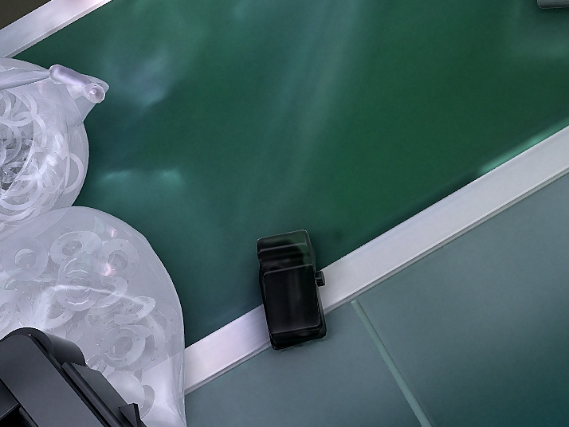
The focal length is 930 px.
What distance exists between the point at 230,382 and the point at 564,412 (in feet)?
1.069

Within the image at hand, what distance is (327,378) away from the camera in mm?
930

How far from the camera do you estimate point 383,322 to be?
937 millimetres

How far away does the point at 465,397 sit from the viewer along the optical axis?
0.905m

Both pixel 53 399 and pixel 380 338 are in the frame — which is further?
pixel 380 338

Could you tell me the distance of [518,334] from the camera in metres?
0.914

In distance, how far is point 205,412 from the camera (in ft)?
3.081

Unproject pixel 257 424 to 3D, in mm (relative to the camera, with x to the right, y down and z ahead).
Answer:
(-27, 209, 928)

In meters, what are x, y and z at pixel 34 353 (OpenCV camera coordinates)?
(-0.201, 0.113, 0.751)

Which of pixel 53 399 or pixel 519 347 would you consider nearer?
pixel 53 399

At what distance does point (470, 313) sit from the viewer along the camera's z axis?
0.927m

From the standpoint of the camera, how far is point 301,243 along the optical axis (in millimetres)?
934

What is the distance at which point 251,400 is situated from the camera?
0.935m

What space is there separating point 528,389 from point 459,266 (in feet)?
0.448

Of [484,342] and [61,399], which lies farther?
[484,342]

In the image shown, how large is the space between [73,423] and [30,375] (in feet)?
0.182

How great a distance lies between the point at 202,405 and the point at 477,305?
294 mm
